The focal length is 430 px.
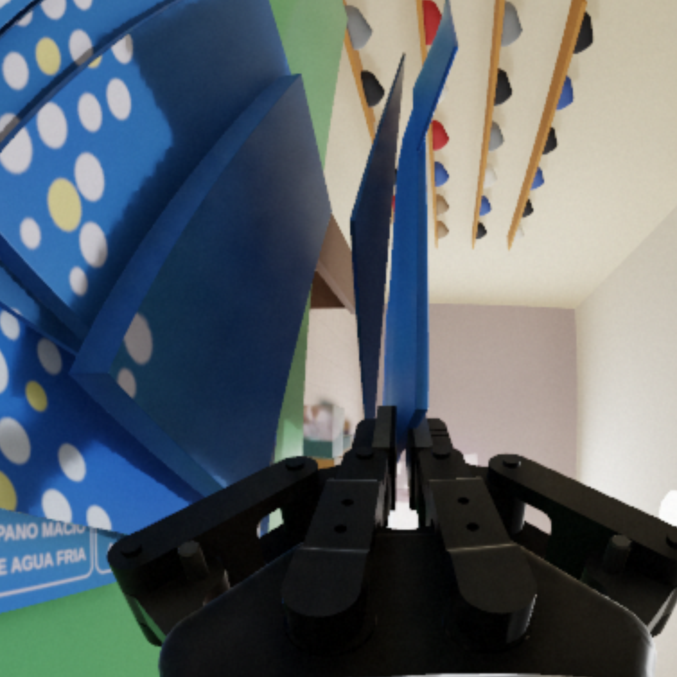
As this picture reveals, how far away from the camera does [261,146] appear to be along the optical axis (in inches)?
9.95

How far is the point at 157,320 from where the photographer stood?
15.9 centimetres

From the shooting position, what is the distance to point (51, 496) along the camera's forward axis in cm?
13.4

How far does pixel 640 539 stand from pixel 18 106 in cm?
23.9

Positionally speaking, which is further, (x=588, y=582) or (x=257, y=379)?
(x=257, y=379)

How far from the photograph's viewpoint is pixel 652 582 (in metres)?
0.060

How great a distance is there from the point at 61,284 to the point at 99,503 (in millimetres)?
92

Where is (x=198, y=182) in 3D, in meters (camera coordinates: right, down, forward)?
(-0.072, -0.081, 0.206)

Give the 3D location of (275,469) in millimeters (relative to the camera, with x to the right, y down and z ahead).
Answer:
(-17, 33, 108)

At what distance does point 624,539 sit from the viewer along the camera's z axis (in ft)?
0.215

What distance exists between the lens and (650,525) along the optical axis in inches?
2.67

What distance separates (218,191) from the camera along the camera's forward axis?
0.204 meters

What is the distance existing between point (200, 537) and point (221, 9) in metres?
0.302

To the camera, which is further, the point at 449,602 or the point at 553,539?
the point at 553,539

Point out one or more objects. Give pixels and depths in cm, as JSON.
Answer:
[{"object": "flat blue box", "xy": [419, 275], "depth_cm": 14.5}]

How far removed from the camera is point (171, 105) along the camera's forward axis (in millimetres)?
199

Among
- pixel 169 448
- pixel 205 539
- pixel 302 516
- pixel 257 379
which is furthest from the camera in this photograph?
pixel 257 379

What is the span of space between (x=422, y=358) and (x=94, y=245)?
0.139 meters
